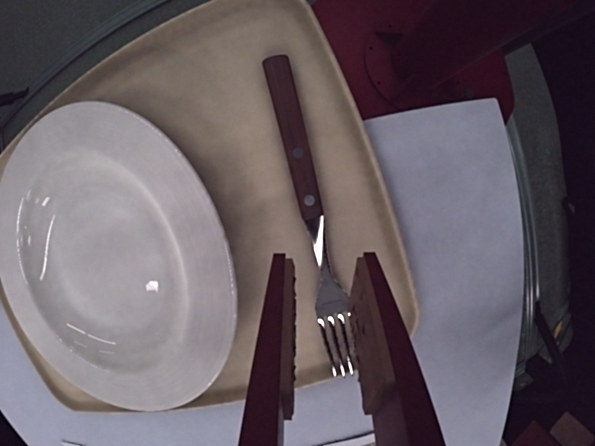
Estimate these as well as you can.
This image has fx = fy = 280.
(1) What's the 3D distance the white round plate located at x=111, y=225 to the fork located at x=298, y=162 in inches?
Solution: Roughly 5.0 inches
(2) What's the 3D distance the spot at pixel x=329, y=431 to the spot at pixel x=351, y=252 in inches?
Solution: Roughly 6.7 inches
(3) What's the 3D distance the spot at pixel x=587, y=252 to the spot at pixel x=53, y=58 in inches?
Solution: Roughly 95.3 inches
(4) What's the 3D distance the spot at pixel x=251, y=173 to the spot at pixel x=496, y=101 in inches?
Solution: Roughly 7.2 inches
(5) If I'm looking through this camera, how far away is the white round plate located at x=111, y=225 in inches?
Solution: Roughly 6.2 inches
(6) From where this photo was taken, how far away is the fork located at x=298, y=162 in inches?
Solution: Roughly 5.9 inches
